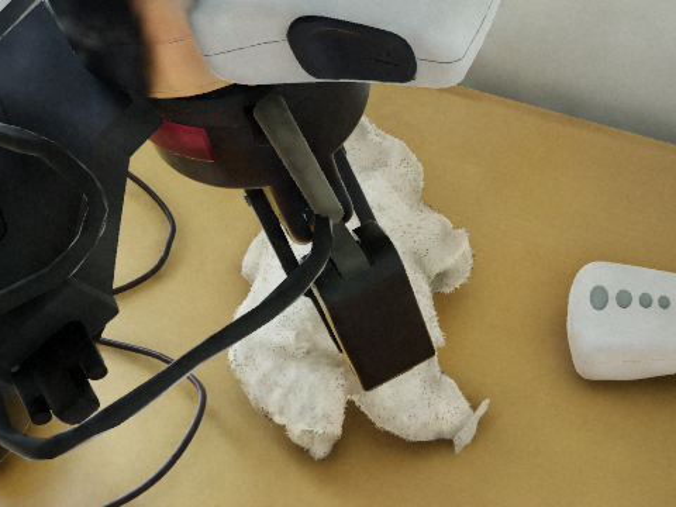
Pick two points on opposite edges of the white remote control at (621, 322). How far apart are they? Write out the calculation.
True span ≈ 5.8 cm
Endpoints: (621, 264), (621, 379)
Span in the image = 379 − 264 = 115 px
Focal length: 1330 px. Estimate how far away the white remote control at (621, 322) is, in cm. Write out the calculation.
Depth = focal length × true span ÷ span in the image = 1330 × 5.8 ÷ 115 = 67.1 cm
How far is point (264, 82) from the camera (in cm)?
34.8
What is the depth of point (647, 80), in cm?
77.4
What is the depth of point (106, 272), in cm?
34.6
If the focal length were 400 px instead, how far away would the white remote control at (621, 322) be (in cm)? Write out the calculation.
Depth = focal length × true span ÷ span in the image = 400 × 5.8 ÷ 115 = 20.2 cm
